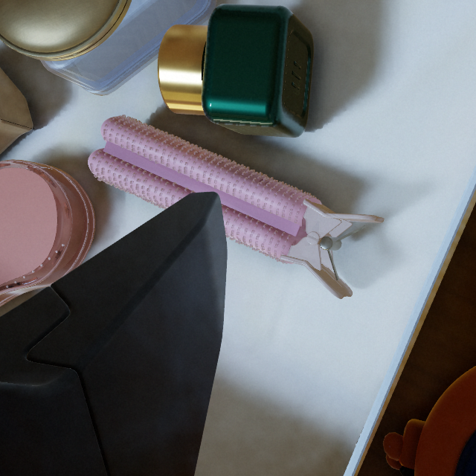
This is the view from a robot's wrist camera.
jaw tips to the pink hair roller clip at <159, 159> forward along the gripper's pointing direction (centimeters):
14.4
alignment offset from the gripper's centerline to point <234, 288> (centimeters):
4.2 left and 10.3 down
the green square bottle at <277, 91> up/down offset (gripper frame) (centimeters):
2.6 down
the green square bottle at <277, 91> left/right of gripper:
left
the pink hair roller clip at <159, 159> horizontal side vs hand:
left
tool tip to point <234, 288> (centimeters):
17.6
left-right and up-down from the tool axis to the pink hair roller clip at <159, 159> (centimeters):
6.5 left and 5.4 down
